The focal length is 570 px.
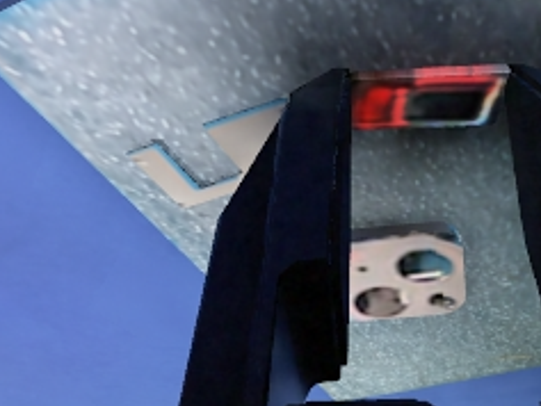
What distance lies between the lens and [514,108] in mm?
94

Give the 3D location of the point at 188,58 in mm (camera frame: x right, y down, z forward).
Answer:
(-15, -27, 111)

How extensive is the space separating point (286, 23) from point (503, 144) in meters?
0.05

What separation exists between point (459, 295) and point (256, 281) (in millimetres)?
100

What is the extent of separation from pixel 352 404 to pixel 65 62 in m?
0.10

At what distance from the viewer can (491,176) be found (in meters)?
0.13

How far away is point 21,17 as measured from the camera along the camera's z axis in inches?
4.27

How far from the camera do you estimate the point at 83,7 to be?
0.346ft

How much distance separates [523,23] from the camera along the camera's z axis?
97 millimetres

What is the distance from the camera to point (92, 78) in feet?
0.38

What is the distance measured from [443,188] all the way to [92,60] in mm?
78

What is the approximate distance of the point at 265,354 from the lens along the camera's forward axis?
0.178 feet

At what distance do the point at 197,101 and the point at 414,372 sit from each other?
0.13 meters

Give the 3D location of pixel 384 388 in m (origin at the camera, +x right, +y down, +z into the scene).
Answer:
(0.043, 0.070, 0.211)

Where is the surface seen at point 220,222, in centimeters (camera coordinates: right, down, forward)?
(-0.6, 0.2, 7.5)

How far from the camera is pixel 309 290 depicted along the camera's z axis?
6.5 cm

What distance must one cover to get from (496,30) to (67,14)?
76mm

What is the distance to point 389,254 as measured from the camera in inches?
5.57
